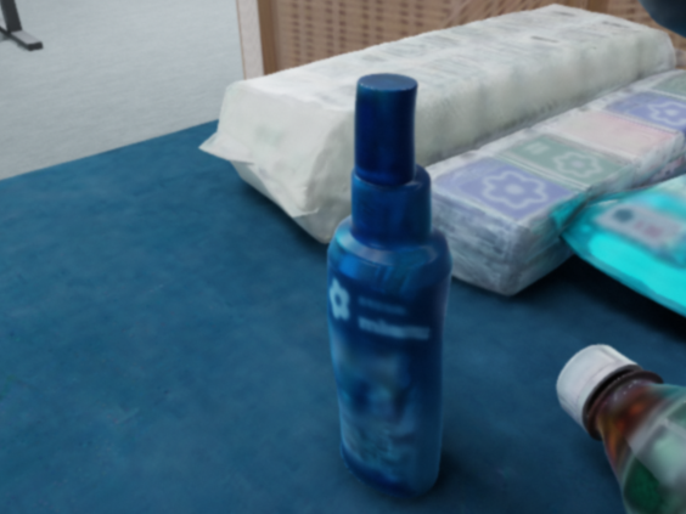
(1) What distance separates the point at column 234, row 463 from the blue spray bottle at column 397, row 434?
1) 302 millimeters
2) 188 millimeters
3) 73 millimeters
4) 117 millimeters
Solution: 3)
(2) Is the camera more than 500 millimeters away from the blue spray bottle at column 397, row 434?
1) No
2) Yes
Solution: 1)
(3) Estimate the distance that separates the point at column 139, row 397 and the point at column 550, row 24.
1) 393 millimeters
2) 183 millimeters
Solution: 1)
